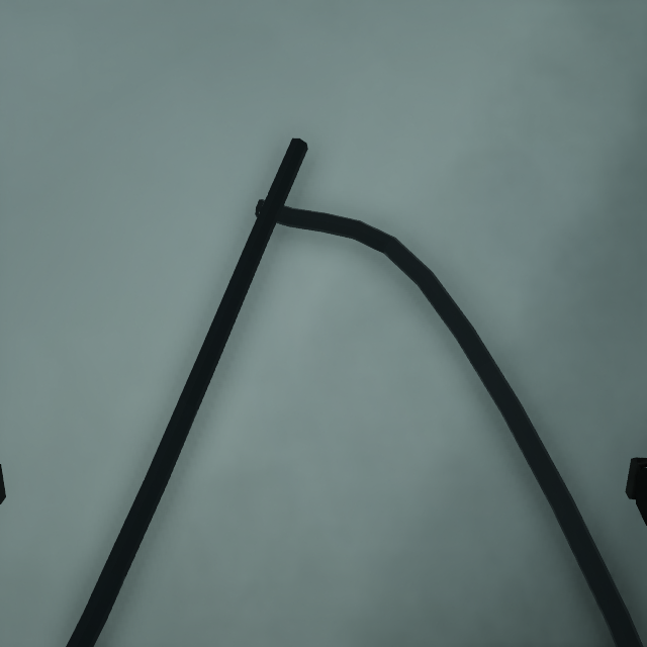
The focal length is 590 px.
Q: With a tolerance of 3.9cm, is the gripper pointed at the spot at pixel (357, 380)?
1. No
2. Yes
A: 2.
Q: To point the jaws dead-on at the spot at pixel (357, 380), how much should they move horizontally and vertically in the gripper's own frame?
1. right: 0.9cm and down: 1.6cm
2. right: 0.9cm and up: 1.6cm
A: 1.
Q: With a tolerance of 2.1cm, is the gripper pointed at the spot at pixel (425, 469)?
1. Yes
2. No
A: 2.
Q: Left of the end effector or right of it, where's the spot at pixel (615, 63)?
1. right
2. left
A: 1.
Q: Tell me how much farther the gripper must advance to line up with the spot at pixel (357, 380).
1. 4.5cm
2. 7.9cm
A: 2.
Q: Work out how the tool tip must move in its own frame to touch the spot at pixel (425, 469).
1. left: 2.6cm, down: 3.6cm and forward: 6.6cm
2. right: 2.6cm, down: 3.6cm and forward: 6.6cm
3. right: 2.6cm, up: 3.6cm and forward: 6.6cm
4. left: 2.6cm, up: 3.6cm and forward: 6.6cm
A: 2.
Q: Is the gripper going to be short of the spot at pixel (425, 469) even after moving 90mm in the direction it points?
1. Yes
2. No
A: 2.
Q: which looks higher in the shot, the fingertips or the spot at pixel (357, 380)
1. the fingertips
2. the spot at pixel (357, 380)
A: 2.
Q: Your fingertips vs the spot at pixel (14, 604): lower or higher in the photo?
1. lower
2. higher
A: 2.
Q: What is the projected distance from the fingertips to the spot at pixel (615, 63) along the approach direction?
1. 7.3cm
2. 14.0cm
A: 2.
